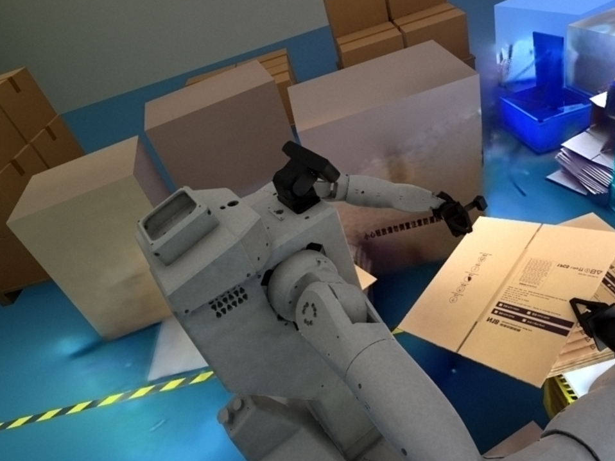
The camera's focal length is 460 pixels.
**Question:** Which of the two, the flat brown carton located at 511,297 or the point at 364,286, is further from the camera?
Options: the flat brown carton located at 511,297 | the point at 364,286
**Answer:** the point at 364,286

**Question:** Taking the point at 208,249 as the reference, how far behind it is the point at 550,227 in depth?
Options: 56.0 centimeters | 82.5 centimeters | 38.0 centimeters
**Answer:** 38.0 centimeters

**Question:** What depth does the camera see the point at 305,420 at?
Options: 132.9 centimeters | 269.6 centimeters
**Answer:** 132.9 centimeters

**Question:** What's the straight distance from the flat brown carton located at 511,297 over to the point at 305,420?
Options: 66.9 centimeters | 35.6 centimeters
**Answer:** 66.9 centimeters

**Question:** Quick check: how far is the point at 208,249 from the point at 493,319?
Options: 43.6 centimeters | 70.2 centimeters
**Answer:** 70.2 centimeters

